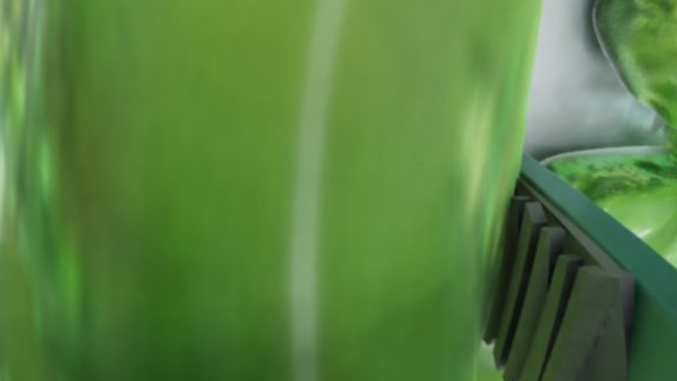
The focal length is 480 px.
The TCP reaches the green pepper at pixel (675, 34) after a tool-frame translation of 12 cm to the right, 4 cm up and 4 cm forward.
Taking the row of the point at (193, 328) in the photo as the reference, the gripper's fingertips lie above it.
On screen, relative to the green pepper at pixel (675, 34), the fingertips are lower.
